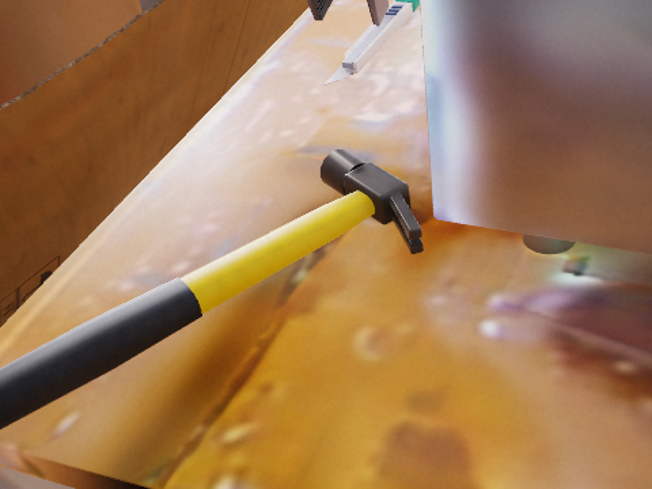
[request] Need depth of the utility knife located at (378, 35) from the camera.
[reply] Maybe 79.0 cm.
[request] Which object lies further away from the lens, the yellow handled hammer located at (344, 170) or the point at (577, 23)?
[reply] The farther one is the yellow handled hammer located at (344, 170).
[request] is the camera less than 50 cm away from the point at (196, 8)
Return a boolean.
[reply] false
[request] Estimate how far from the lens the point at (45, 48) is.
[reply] Approximately 152.7 cm.
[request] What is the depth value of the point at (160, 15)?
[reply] 105.0 cm from the camera.
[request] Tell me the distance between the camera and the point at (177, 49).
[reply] I'd estimate 114.3 cm.
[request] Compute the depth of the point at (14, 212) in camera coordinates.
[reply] Its depth is about 102.0 cm.
